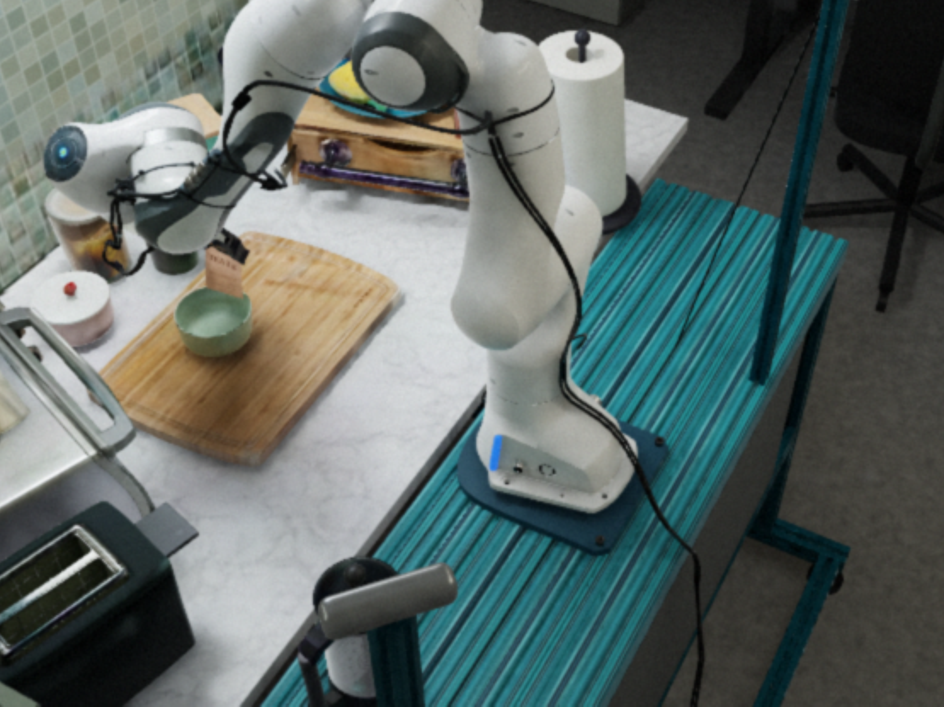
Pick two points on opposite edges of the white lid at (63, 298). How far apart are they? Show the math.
Physical size ≈ 11.4 cm
Opposite edges: (31, 298), (108, 298)
Size in pixels = 108 - 31 = 77 px
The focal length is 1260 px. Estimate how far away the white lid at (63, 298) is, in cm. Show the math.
Distance = focal length * physical size / size in pixels = 1260 * 11.4 / 77 = 186.5 cm
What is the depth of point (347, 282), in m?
1.987
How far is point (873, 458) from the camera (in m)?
2.920
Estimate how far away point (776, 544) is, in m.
2.640
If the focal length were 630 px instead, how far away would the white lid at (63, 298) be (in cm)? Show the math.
Distance = focal length * physical size / size in pixels = 630 * 11.4 / 77 = 93.3 cm
